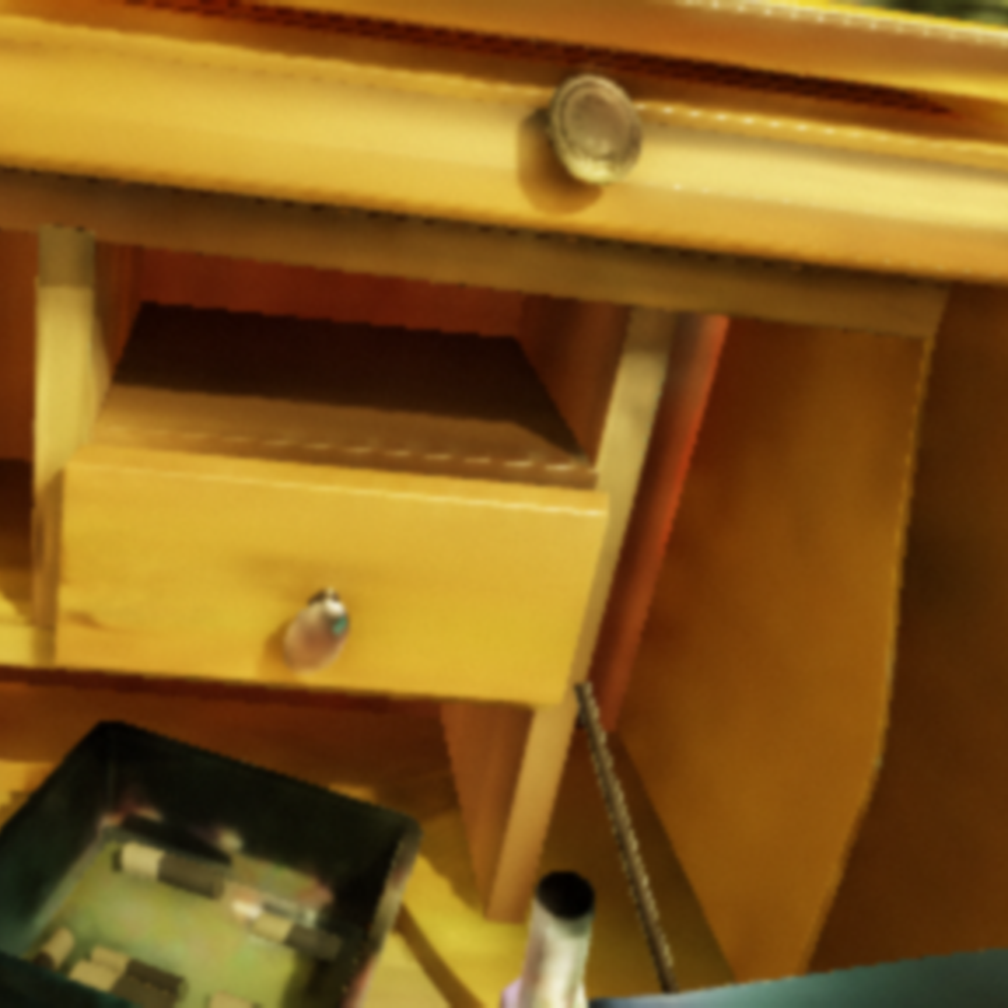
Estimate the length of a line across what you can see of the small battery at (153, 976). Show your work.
True size ≈ 4.5 cm
Opposite edges: (95, 950), (188, 993)
Size in pixels = sqrt((188 - 95)^2 + (993 - 950)^2) = 102 px
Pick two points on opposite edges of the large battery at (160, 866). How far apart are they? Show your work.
True size ≈ 5.1 cm
Opposite edges: (123, 854), (223, 888)
Size in pixels = sqrt((223 - 123)^2 + (888 - 854)^2) = 106 px
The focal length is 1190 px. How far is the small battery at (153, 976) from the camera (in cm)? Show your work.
Distance = focal length * true size / size in pixels = 1190 * 4.5 / 102 = 52.5 cm
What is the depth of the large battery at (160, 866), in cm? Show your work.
Distance = focal length * true size / size in pixels = 1190 * 5.1 / 106 = 57.3 cm
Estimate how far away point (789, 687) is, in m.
0.52
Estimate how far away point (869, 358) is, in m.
0.48
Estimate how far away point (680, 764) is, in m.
0.62
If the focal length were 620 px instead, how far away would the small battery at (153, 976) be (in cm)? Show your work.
Distance = focal length * true size / size in pixels = 620 * 4.5 / 102 = 27.4 cm
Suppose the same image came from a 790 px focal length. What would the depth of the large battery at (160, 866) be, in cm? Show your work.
Distance = focal length * true size / size in pixels = 790 * 5.1 / 106 = 38.0 cm
